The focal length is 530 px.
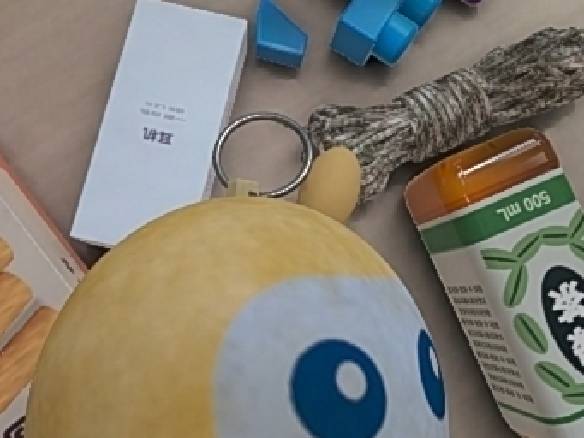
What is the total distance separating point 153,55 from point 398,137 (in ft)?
0.44

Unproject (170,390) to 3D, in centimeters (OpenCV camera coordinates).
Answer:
(-2.1, 2.9, 8.7)

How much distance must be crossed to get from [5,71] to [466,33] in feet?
0.89

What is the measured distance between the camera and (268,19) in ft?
0.98

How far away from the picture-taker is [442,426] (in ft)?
0.38

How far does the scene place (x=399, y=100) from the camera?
11.49 inches

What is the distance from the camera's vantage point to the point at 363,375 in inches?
3.84

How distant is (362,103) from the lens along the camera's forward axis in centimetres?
31.6

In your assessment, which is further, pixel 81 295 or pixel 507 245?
pixel 507 245

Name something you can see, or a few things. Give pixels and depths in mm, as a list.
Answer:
- light blue block (374, 14): 291 mm
- orange tea bottle (540, 303): 245 mm

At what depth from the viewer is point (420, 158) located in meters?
0.29

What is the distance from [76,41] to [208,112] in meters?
0.10

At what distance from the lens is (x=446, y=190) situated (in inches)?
9.95

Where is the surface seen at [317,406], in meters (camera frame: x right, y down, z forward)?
(0.004, 0.032, 0.091)

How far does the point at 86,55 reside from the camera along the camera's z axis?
1.002 feet

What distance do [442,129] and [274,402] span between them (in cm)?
22.6

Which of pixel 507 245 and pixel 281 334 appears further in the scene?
pixel 507 245
